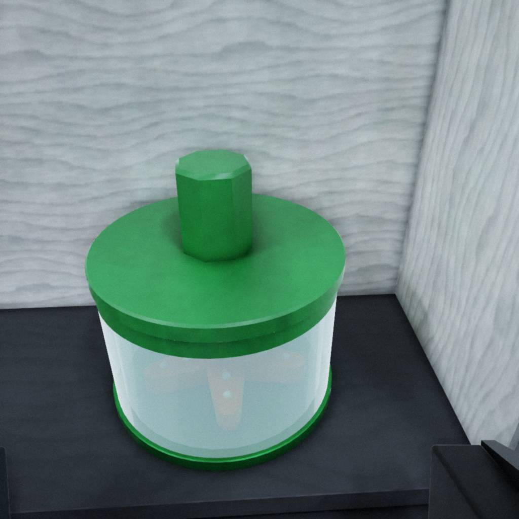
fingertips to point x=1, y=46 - 5.2 in
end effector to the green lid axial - 1.0 in
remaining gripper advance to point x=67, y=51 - 2.1 in
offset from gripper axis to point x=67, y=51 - left: 1.8 in and up: 4.0 in
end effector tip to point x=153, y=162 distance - 4.0 in
